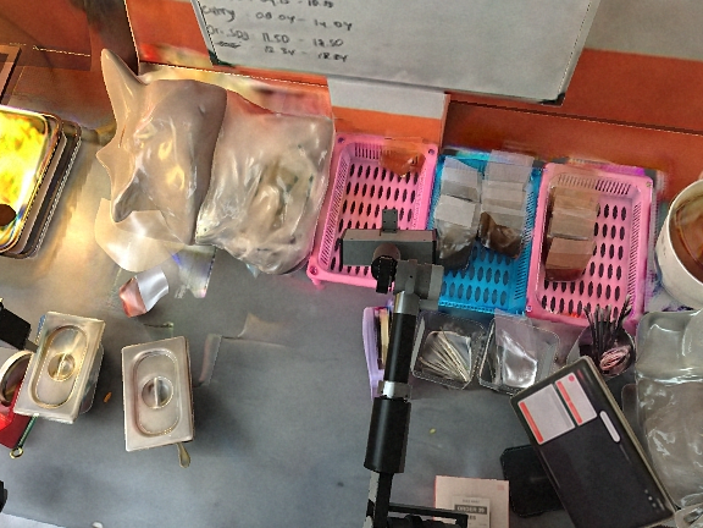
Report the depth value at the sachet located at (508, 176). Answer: Roughly 1.37 m
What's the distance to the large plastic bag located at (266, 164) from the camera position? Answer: Roughly 1.31 m
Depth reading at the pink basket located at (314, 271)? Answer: Roughly 1.33 m
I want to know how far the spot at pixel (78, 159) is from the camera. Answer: Roughly 1.51 m
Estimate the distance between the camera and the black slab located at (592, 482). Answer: Roughly 1.12 m
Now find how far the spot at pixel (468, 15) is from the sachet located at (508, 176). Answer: Roughly 0.39 m
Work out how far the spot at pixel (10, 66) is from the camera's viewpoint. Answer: Roughly 1.60 m
